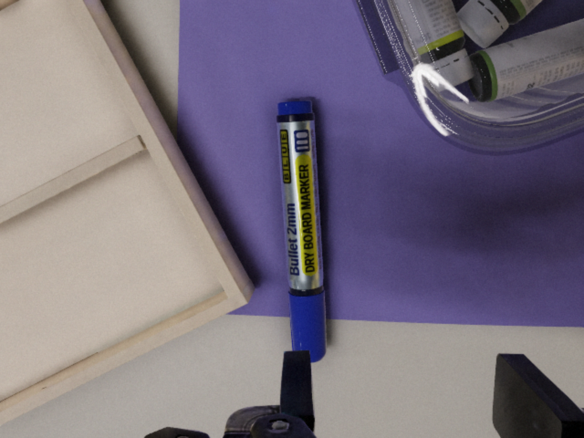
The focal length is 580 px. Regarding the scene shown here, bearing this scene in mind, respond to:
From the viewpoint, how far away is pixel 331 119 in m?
0.289

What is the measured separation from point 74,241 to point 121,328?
0.051 m

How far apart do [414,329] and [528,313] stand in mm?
61

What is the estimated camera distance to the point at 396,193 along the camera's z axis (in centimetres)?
29.6

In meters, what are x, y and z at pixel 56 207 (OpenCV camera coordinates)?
(-0.119, -0.006, 0.292)

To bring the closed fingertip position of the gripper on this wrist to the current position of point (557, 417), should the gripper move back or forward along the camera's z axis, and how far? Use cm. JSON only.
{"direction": "back", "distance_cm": 3.9}

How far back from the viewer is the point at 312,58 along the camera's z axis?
28.4 cm

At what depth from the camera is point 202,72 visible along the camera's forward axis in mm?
284

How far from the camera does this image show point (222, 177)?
293 millimetres

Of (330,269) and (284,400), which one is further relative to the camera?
(330,269)

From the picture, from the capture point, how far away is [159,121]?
27.5 cm

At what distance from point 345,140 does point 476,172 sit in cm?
6.9

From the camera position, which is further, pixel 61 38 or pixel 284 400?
pixel 61 38

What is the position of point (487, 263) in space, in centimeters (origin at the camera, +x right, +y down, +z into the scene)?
(10.2, 2.3, 30.4)

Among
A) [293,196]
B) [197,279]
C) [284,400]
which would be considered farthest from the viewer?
[197,279]

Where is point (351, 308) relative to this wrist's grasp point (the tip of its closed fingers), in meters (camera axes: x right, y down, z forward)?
(0.001, 0.002, 0.143)

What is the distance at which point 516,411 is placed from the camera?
0.473 ft

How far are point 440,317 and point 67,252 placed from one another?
0.197 meters

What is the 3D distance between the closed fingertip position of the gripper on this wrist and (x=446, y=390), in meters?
0.170

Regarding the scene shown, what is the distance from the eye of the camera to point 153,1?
0.279 meters

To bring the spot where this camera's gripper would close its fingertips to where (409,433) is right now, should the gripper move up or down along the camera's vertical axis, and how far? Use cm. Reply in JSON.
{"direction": "down", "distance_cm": 7.3}

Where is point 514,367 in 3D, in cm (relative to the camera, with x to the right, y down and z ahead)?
(5.7, 3.8, 14.8)

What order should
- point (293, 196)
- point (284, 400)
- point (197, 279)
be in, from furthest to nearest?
1. point (197, 279)
2. point (293, 196)
3. point (284, 400)

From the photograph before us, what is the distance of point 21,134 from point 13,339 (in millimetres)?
107

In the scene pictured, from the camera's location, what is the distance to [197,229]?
26.8 centimetres

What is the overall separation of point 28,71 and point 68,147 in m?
0.040

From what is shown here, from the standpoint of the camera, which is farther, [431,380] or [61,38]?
[431,380]
